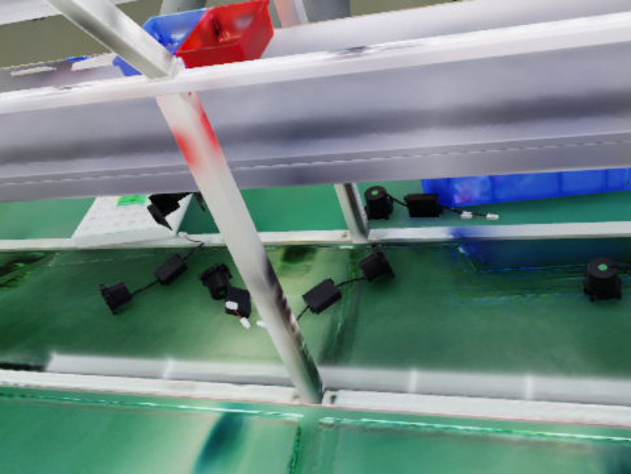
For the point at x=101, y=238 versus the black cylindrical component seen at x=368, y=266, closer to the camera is the black cylindrical component seen at x=368, y=266.
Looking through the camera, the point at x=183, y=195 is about 1.80m away.
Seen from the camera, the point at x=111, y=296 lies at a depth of 1.75m.
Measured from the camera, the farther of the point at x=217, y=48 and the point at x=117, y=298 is the point at x=117, y=298.
